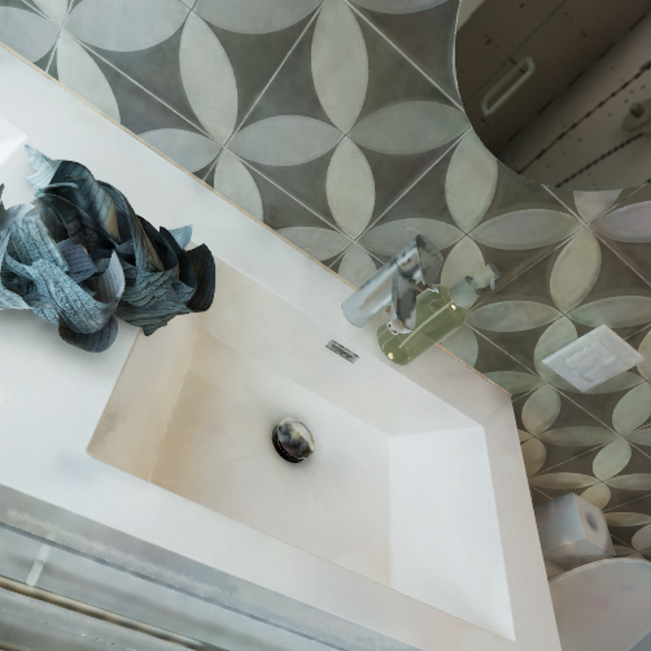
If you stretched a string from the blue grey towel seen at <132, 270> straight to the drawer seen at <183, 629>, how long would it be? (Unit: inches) Between the blue grey towel seen at <132, 270> and the drawer seen at <183, 629>, the distance is 15.5 inches.
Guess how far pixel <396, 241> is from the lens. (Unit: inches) Pixel <396, 241> lies at roughly 32.5 inches from the camera.
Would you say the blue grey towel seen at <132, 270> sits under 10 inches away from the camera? No.
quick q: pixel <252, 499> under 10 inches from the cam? No.
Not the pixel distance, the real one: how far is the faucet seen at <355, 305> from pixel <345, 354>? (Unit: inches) The faucet seen at <355, 305> and pixel <345, 354> are 2.9 inches apart.
